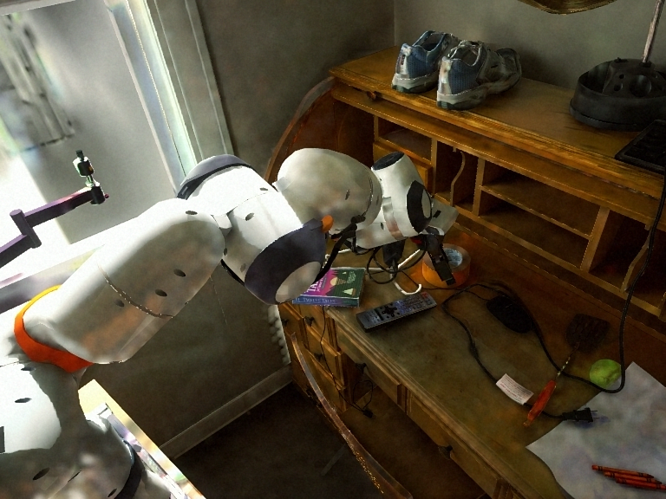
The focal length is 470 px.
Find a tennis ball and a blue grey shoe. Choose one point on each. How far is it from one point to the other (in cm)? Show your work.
Tennis ball: pixel (605, 377), depth ≈ 86.8 cm
Blue grey shoe: pixel (473, 82), depth ≈ 92.5 cm
Gap in the image plane ≈ 61.0 cm
Depth gap = 92.5 - 86.8 = 5.7 cm
Total distance = √(gap in the image plane² + depth gap²) = √(61.0² + 5.7²) = 61.3 cm
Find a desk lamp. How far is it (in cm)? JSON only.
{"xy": [611, 97], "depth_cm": 80.1}
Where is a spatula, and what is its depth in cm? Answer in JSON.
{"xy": [545, 395], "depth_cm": 88.2}
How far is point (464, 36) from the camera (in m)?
1.191
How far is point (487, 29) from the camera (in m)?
1.129
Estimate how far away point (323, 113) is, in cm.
127.5
